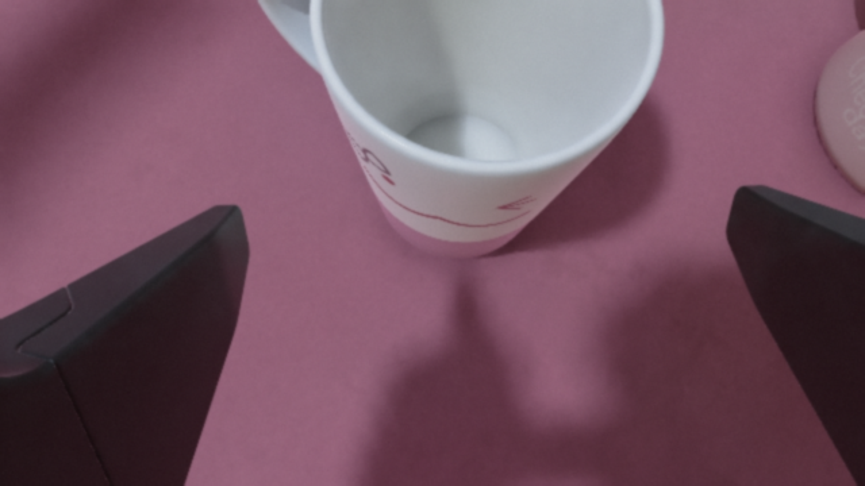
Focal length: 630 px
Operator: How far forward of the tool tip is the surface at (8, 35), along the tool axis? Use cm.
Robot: 16.8
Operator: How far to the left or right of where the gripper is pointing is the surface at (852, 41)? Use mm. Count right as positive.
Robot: 161
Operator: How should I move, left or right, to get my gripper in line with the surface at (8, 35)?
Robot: left
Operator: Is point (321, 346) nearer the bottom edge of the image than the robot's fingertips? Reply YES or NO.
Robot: YES.
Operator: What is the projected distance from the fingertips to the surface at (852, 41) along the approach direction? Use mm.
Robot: 154
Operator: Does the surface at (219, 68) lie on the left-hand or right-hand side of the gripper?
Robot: left
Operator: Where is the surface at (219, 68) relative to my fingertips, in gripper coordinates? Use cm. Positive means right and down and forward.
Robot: -9.1, 1.7, 15.8
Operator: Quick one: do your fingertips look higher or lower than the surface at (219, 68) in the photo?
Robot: Lower.
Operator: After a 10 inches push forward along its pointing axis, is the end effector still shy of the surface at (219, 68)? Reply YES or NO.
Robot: NO.
